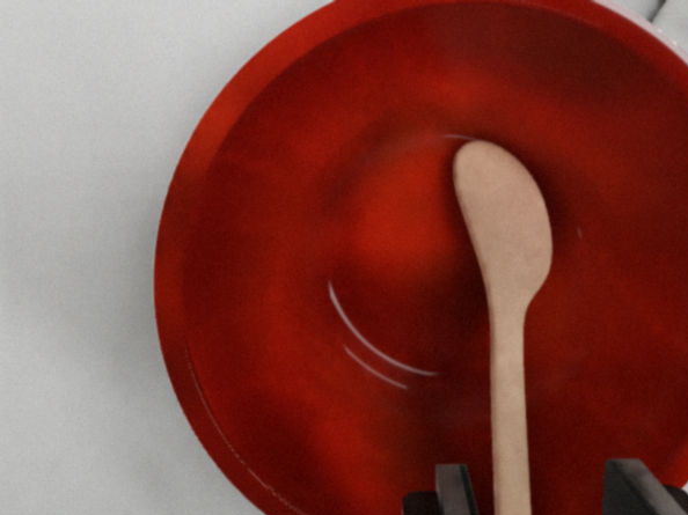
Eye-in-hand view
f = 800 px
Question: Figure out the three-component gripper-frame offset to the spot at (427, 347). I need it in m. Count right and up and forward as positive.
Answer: -0.014, 0.003, 0.106

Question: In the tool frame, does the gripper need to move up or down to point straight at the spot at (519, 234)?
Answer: up

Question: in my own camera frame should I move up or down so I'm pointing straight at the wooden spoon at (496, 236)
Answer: up

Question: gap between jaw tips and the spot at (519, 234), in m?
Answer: 0.100

